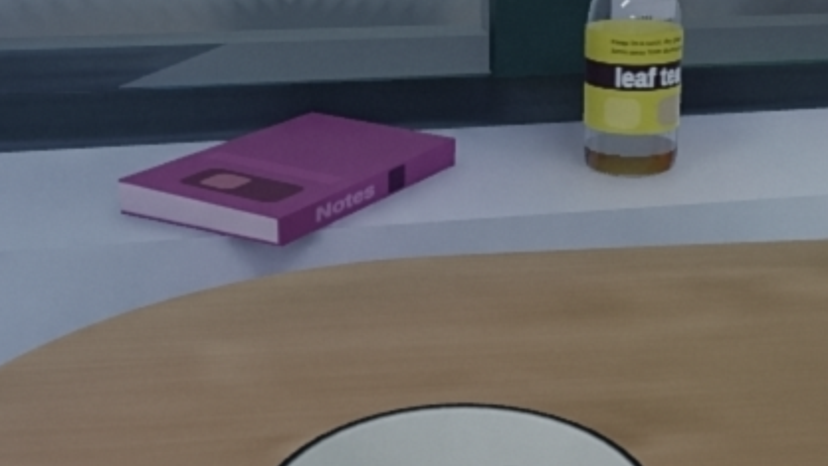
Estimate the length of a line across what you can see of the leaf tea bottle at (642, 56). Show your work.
Real size: about 8.3 cm
Opposite edges: (584, 56), (680, 56)
Size in the image = 680 - 584 = 96 px
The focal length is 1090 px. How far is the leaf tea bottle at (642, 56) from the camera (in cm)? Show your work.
Depth = focal length * real size / size in the image = 1090 * 8.3 / 96 = 94.2 cm
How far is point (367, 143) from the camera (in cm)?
96.5
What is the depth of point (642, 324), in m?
0.524
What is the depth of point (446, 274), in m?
0.585
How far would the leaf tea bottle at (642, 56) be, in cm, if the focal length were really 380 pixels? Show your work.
Depth = focal length * real size / size in the image = 380 * 8.3 / 96 = 32.9 cm
